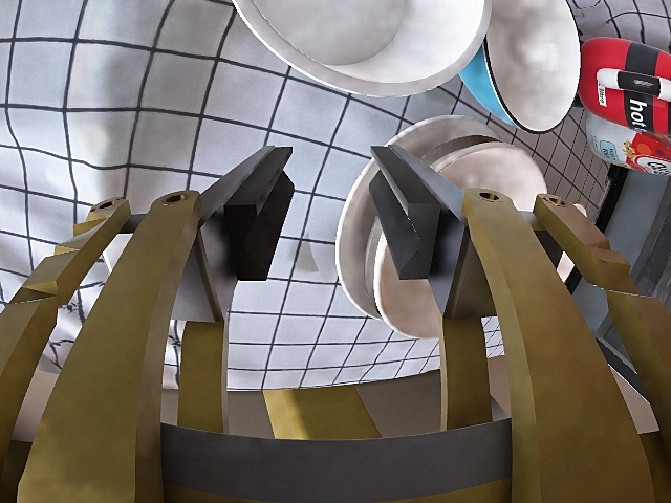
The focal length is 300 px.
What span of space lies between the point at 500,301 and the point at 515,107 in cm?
26.7

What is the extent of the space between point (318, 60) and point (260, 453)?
0.205 meters

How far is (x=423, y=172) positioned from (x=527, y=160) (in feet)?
0.502

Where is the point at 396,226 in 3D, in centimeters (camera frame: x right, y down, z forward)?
(1.7, -0.7, 8.5)

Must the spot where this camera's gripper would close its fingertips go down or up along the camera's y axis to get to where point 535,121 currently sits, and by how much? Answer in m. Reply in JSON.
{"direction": "up", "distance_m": 0.075}

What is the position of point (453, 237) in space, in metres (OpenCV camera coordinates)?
(0.023, -0.003, 0.057)

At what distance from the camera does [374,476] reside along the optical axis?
0.017 meters

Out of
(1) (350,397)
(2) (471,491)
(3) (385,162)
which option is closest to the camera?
(2) (471,491)

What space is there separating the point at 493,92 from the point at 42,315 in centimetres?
22.2

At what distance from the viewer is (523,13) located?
6.77 inches

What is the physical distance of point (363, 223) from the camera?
0.245 metres

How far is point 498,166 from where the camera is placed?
20.7 centimetres

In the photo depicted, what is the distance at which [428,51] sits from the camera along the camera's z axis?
14.7 cm

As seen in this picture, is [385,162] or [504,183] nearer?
[385,162]

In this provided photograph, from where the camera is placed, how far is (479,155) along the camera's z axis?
195 millimetres

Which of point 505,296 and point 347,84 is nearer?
point 505,296

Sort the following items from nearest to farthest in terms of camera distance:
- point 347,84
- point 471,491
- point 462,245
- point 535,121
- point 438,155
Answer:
point 471,491
point 462,245
point 347,84
point 438,155
point 535,121

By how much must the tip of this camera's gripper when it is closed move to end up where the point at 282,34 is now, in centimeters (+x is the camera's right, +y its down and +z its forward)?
(-3.1, -10.1, 2.8)

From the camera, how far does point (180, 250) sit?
3.8cm

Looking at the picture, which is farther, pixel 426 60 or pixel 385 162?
pixel 426 60

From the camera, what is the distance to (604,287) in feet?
0.097

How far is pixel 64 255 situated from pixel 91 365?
28mm

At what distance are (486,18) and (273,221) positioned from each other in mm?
166

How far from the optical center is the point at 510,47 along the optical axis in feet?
0.672

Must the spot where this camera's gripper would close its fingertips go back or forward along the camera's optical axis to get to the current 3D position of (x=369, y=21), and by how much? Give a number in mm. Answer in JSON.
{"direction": "forward", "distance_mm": 40}

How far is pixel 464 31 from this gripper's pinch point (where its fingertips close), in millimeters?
118

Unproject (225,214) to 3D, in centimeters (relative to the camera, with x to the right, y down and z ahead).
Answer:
(-2.4, -0.8, 6.4)
